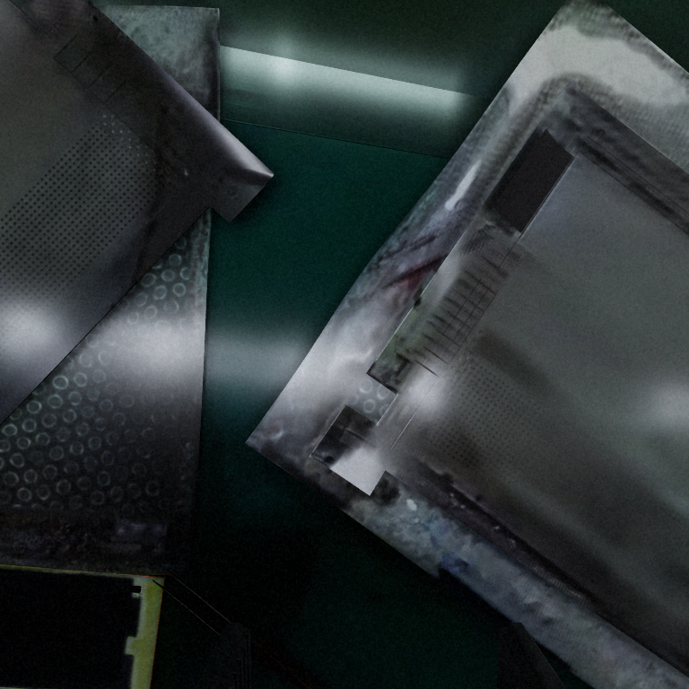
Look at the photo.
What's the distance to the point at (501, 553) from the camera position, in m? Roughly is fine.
It's roughly 0.21m from the lens.
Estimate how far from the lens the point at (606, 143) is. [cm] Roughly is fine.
About 21cm.
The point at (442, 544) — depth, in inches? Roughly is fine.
8in or so.
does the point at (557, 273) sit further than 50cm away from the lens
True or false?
False
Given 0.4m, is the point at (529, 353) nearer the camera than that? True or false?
True
